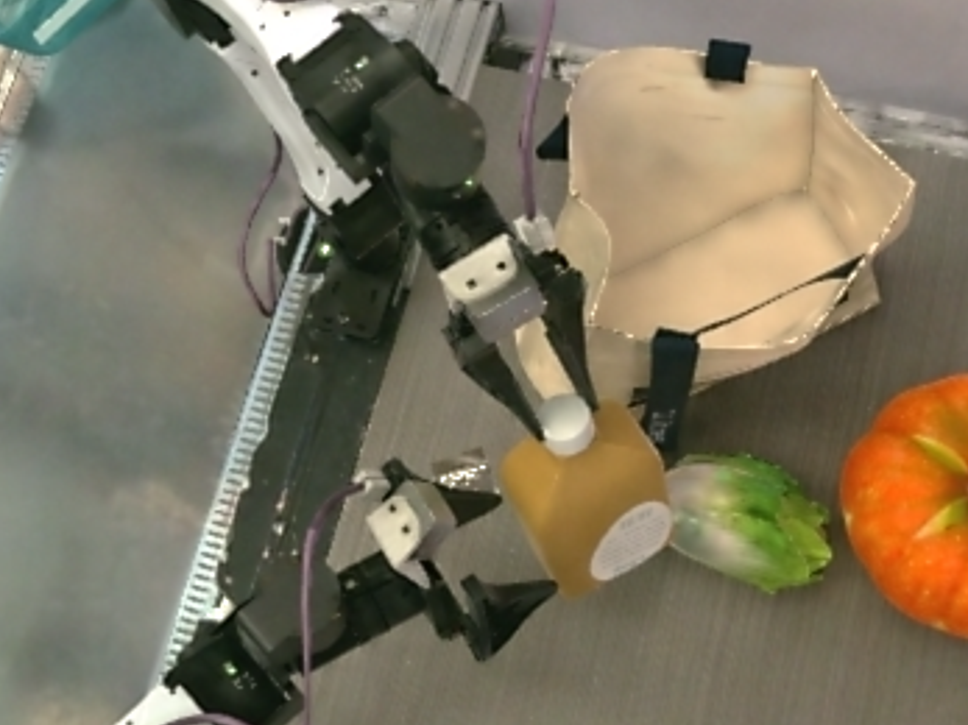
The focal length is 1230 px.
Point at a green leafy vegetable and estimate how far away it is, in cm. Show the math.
Pixel: (760, 533)
Edges: (723, 571), (772, 463)
Size in the image = √((772 − 723)² + (571 − 463)²) = 119 px
Real size ≈ 11.4 cm
Depth = focal length × real size ÷ size in the image = 1230 × 11.4 ÷ 119 = 117.8 cm
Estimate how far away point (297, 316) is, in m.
1.276
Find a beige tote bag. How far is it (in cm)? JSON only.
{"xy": [765, 241], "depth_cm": 124.7}
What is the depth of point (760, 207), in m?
1.257
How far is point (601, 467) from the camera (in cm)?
87.7
